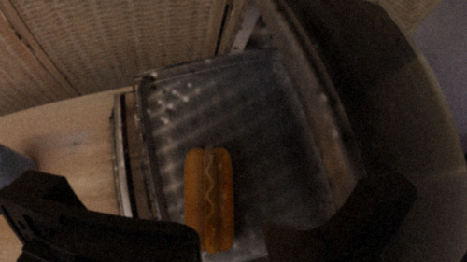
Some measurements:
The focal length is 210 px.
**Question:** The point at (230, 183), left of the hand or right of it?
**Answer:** right

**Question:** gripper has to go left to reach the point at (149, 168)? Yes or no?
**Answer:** yes

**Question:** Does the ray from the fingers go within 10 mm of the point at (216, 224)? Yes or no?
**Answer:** no

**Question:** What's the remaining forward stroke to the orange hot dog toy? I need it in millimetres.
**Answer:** 30

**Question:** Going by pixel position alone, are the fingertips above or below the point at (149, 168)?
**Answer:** below

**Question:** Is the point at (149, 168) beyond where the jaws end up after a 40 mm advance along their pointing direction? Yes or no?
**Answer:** yes

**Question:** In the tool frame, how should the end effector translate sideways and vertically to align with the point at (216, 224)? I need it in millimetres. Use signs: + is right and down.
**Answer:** (1, 23)

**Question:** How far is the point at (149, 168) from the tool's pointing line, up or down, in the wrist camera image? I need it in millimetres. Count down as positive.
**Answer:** -3

